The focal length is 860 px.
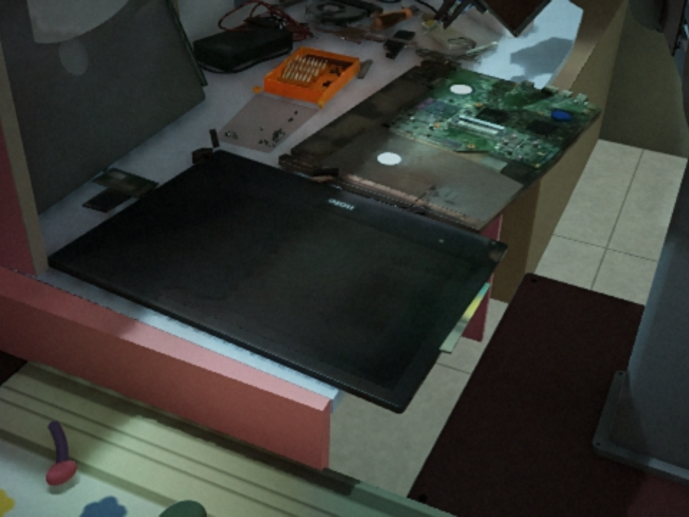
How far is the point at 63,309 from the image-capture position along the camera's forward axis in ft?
2.520

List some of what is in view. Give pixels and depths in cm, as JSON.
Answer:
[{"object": "black rounded case", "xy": [257, 38], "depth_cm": 123.1}, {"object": "small dark rectangular chip", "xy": [116, 180], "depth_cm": 94.1}, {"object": "translucent plastic sheet", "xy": [243, 119], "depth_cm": 107.2}, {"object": "black laptop screen", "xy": [345, 280], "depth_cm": 79.7}, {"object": "orange bit holder tray", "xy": [272, 85], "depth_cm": 113.2}]

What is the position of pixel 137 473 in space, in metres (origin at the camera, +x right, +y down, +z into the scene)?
(-0.169, 0.175, 0.708)

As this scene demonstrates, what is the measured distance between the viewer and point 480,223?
882mm

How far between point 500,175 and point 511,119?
140 mm

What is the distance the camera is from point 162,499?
687 mm

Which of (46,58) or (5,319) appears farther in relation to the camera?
(46,58)

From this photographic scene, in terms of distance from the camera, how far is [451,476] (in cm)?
116.1

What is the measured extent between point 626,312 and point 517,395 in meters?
0.301

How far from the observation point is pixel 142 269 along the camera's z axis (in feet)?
2.634

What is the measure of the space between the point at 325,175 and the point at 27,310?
34.0cm

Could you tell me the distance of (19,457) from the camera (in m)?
0.719

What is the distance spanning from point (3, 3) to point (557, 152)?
61.8 centimetres

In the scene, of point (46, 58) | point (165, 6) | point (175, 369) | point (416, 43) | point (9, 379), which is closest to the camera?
point (175, 369)

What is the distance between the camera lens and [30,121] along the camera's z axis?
88.0cm

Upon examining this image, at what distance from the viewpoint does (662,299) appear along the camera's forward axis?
104.5cm

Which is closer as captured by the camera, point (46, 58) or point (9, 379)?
point (9, 379)

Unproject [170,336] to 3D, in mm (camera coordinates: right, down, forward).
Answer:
(-149, 67, 742)
